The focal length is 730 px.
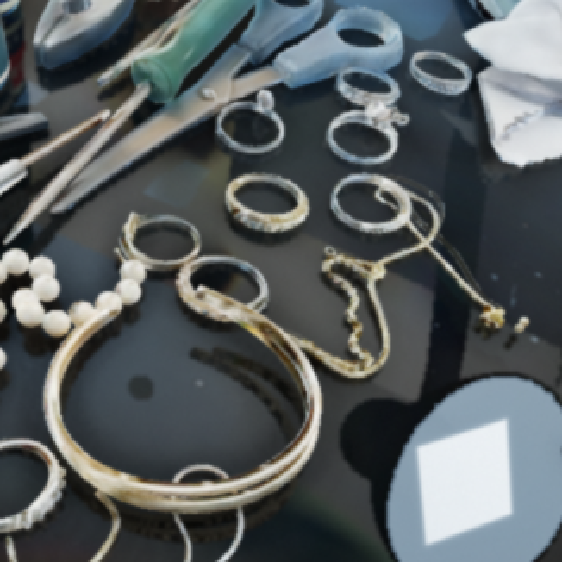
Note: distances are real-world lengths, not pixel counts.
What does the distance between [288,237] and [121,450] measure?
87 millimetres

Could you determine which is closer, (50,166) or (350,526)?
(350,526)

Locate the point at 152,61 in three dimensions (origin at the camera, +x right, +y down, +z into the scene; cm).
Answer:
(-4.0, -6.6, 24.5)

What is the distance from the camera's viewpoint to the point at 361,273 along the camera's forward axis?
0.696 ft

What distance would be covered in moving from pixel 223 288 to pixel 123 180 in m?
0.051

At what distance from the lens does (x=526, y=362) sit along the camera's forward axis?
0.661 ft

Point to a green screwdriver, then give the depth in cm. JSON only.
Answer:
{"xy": [230, 4], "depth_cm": 27.7}

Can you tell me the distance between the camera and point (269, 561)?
0.149 meters

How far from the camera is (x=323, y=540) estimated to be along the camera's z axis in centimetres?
15.4

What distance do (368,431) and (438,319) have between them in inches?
1.81

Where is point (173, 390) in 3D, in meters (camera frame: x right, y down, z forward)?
(-0.027, 0.027, 0.177)

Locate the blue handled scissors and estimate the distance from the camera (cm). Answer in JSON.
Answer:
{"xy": [149, 135], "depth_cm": 23.9}

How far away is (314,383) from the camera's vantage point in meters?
0.166

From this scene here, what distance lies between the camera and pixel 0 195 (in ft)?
0.703

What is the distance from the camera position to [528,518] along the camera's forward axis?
6.57 inches

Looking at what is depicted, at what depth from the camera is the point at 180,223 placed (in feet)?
0.706

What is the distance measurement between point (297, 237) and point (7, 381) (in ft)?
0.307
